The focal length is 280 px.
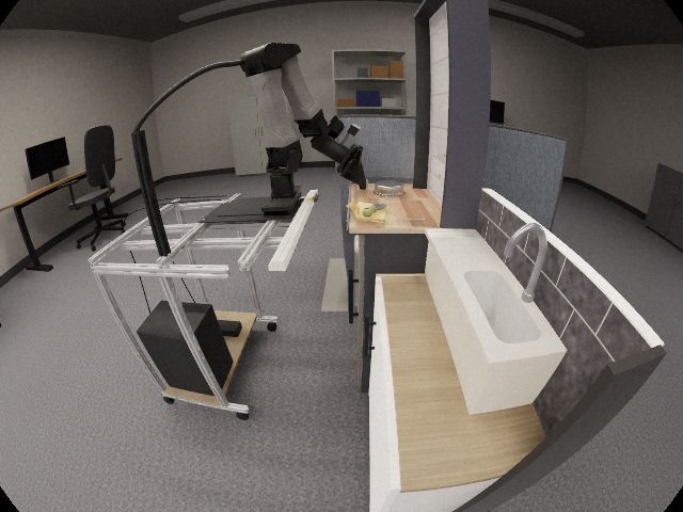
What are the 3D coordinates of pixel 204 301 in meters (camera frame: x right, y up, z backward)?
(-0.588, -0.194, -1.110)

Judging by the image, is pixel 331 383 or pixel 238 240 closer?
pixel 238 240

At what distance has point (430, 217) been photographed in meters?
0.654

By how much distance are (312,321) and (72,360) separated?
127.1 cm

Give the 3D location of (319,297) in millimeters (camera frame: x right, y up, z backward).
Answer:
(-108, -202, -1386)

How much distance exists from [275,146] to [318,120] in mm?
157

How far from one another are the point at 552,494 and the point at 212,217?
126.3cm

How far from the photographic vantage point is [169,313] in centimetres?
73.3

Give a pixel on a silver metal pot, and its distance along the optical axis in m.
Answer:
[394,190], 0.796 m

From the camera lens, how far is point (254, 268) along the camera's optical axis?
1.647 metres

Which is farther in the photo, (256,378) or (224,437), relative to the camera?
(256,378)

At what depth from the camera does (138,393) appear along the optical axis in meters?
0.815

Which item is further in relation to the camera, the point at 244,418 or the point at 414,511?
the point at 244,418

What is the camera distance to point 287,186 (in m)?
0.702

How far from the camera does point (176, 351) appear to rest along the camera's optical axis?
66.9 centimetres

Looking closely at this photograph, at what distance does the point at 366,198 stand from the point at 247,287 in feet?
3.133

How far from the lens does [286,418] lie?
799 mm

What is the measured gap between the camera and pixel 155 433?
2.236ft
